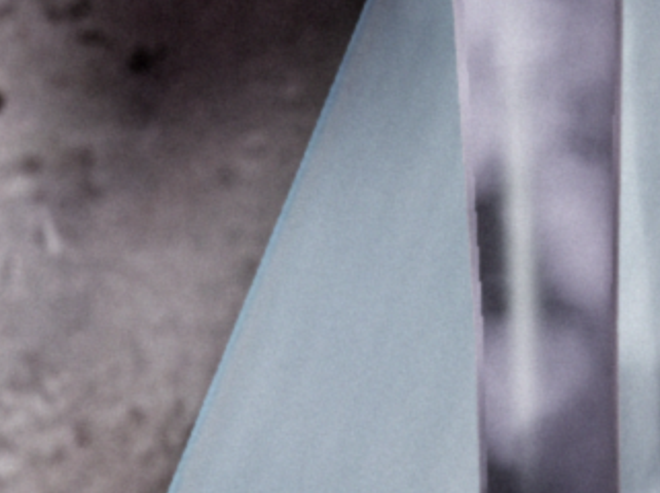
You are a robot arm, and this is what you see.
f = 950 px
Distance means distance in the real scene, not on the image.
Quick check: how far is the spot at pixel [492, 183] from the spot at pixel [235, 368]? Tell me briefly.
Best guess: 101 mm.

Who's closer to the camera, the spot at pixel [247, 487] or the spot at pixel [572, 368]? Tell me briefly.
Should be the spot at pixel [572, 368].

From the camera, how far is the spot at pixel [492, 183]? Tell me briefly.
130 mm.

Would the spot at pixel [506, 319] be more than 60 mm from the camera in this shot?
Yep

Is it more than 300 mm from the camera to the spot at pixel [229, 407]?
Nope

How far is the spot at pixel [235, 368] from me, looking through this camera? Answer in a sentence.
It's 214 mm away.

